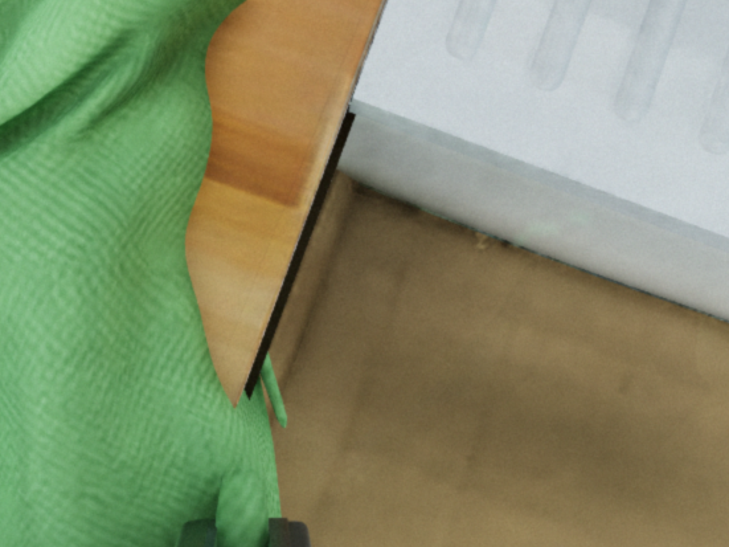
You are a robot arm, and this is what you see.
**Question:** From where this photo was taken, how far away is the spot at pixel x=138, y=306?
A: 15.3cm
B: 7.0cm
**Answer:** A

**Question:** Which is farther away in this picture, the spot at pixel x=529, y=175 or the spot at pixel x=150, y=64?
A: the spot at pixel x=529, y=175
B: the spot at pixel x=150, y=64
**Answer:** A

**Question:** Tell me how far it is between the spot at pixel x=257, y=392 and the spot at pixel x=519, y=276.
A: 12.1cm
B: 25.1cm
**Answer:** A

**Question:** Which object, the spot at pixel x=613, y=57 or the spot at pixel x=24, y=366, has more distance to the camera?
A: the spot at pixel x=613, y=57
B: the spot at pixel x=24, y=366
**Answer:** A

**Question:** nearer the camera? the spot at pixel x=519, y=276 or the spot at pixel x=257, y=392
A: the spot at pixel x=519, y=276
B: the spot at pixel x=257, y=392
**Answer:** B

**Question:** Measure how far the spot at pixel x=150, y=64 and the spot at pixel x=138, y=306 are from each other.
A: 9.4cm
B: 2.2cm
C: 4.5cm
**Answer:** C

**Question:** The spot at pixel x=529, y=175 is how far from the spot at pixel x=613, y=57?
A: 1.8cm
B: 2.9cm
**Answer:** B

